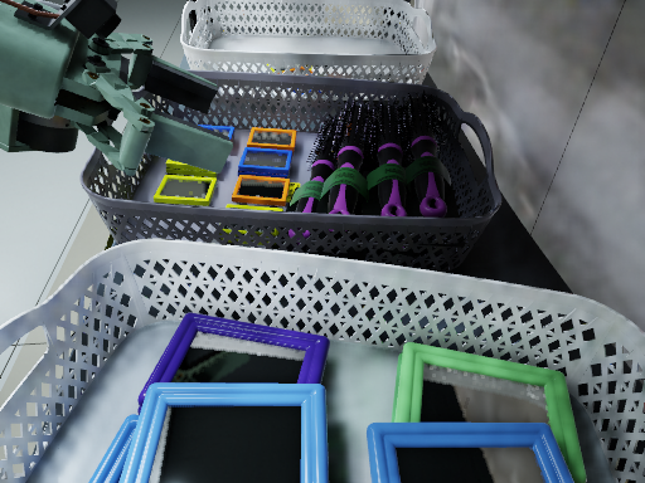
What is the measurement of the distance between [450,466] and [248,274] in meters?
0.213

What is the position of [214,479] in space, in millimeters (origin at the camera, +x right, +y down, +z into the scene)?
(-54, 119, 239)

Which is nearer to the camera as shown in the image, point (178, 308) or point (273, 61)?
point (178, 308)

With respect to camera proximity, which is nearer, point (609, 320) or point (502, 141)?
point (609, 320)

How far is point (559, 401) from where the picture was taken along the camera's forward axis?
0.289 meters

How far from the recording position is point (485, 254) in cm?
43.4

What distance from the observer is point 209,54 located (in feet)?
1.946

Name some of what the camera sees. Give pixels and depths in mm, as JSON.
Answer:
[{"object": "white basket", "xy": [135, 357], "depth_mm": 322}, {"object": "small orange mirror", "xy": [277, 196], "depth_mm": 470}, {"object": "hair brush", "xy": [389, 204], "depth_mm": 396}, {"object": "small blue mirror", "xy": [267, 164], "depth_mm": 503}]

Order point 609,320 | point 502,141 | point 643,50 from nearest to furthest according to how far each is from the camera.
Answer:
point 609,320, point 643,50, point 502,141

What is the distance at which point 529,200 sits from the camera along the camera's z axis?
499mm

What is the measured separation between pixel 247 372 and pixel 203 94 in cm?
21.4

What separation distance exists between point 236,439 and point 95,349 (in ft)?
0.381

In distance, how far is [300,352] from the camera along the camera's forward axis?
314mm

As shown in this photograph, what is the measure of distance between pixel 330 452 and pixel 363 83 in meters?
0.410

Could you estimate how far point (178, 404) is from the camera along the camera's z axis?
269 mm

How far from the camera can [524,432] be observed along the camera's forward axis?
10.33 inches

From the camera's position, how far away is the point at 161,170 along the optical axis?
0.502 metres

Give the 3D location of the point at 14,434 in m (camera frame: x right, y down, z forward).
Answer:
(-0.761, 0.478, 1.185)
